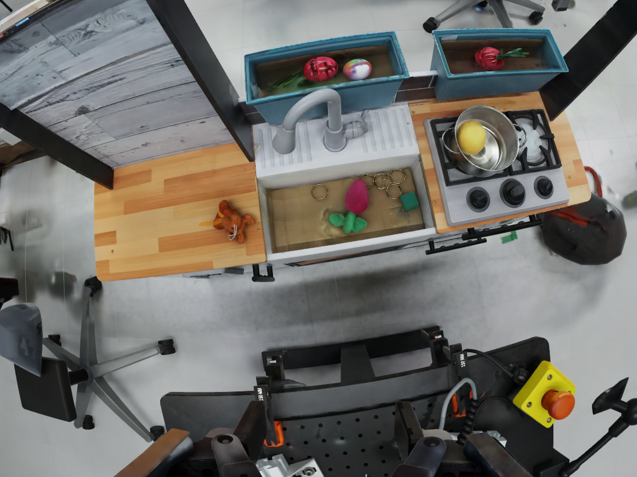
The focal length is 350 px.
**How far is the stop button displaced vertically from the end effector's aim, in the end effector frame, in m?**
0.130m down

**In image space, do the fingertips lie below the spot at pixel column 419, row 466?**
No

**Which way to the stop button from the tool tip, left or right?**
Right

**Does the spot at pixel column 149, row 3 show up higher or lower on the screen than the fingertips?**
Higher

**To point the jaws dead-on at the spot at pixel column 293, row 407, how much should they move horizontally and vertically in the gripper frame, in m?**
0.058m to the left and 0.150m down

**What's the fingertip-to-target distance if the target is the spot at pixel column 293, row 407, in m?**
Around 0.324m

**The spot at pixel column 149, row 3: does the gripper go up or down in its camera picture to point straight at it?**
Up

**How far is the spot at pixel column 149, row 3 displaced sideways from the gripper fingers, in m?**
0.178m to the left

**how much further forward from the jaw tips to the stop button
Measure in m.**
Around 0.194m

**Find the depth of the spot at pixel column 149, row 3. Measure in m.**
Around 0.267m

